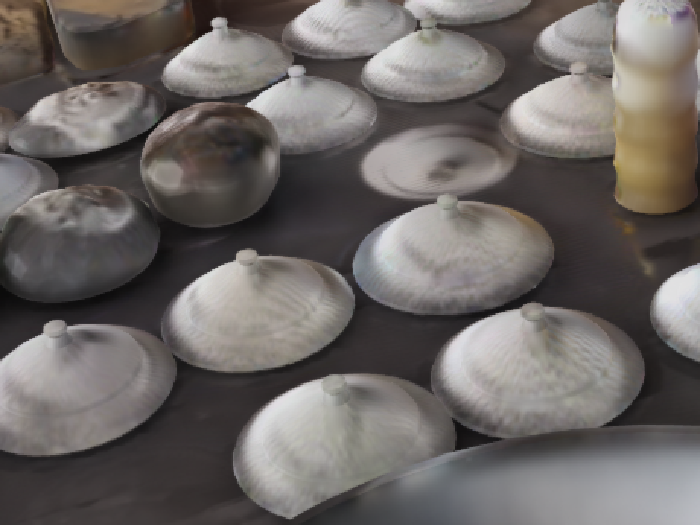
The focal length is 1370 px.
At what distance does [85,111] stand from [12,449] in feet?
0.314

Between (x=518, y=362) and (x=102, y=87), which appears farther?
(x=102, y=87)

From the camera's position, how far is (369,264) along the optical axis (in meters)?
0.221

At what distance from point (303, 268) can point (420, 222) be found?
2.0 cm

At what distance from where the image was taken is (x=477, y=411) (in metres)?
0.187

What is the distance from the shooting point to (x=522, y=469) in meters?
0.145

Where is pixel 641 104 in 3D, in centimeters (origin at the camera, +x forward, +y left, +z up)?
(21.8, -4.7, 2.5)

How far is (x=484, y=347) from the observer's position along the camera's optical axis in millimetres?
192

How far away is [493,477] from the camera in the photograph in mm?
145

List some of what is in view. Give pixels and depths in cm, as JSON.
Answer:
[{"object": "whitish-grey lid", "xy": [575, 388], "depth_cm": 18.5}]

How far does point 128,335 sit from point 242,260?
0.021 m

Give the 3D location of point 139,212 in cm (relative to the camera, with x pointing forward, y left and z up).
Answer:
(23.5, 3.6, 0.9)

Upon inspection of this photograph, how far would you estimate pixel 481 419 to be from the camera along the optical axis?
186mm

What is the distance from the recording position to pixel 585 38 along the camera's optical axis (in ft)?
0.910

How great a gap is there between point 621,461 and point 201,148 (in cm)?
11.4

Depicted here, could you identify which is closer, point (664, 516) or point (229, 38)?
point (664, 516)

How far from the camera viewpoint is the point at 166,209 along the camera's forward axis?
24.1 cm
